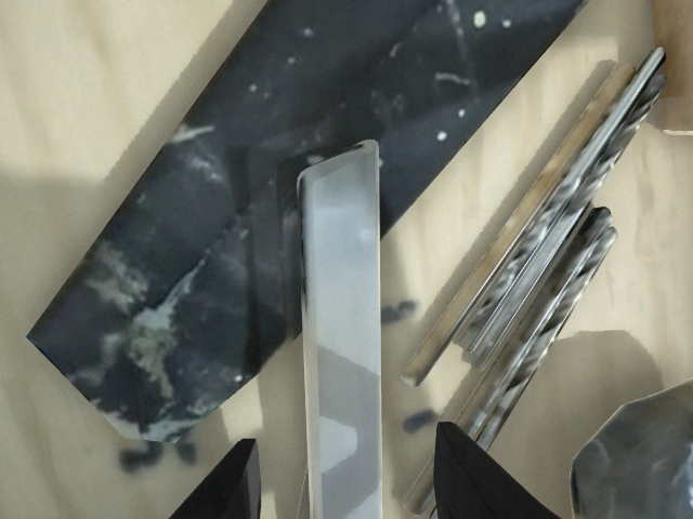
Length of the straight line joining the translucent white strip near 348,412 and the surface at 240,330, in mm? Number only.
24
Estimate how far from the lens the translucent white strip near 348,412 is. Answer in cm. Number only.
10.7
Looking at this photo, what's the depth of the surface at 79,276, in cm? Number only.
9.7
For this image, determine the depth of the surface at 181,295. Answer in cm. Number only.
9.8
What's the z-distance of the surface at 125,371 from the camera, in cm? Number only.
10.0
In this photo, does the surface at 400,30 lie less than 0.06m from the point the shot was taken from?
No
